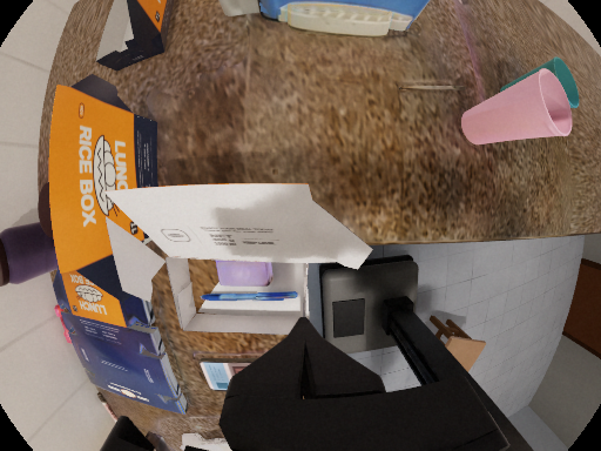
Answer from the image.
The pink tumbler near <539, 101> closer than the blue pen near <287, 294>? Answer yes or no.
Yes

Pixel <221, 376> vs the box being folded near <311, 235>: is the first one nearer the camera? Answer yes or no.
No

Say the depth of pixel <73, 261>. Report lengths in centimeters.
14.9 centimeters

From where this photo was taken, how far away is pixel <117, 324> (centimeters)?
32.1 centimeters

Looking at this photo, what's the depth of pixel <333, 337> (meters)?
1.072 meters

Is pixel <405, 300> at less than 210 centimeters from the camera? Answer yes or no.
Yes

